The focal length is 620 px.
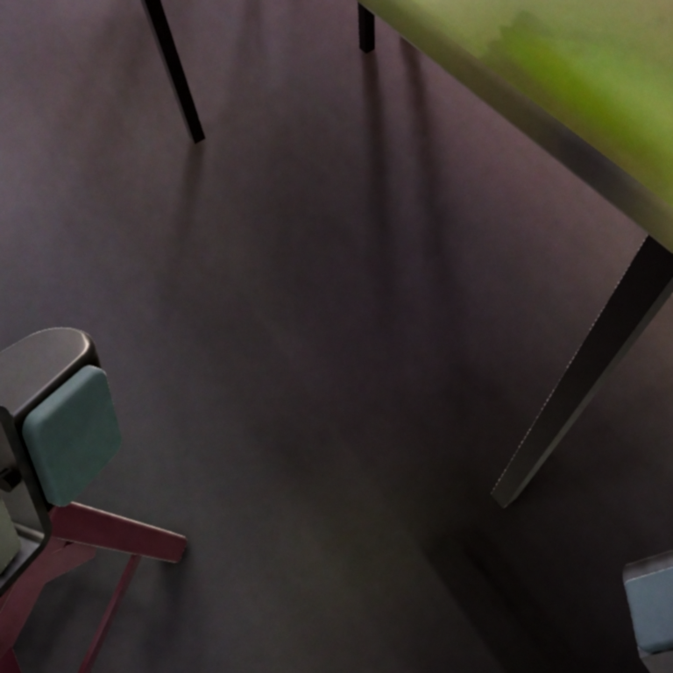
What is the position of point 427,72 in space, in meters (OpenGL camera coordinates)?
(0.224, 0.652, -1.528)

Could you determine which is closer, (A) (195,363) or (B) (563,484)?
(B) (563,484)

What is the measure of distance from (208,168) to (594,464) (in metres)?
1.013

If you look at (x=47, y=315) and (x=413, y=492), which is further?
(x=47, y=315)

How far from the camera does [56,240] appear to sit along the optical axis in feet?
4.413

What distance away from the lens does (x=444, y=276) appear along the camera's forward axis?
123.8 centimetres

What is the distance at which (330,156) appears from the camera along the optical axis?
1413 mm

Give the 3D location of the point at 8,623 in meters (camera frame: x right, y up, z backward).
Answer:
(-0.350, -0.307, -0.662)

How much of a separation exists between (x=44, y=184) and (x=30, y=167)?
0.071 metres

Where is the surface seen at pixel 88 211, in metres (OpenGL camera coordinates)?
(-0.551, 0.278, -1.379)

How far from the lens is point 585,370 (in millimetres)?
579

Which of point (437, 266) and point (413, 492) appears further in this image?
point (437, 266)

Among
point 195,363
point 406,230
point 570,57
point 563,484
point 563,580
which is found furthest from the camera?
point 406,230

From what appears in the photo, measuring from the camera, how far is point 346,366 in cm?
115.5

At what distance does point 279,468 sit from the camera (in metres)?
1.070

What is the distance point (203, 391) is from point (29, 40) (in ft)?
3.970

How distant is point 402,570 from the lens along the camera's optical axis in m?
0.978

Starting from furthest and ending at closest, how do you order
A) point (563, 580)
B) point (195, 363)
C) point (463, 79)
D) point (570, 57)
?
point (195, 363) > point (563, 580) > point (463, 79) > point (570, 57)

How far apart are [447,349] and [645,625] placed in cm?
103.1

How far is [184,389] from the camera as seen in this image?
45.43 inches

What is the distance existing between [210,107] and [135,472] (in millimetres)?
910

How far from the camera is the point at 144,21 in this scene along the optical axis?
5.571 ft

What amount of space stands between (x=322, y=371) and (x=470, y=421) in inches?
11.10
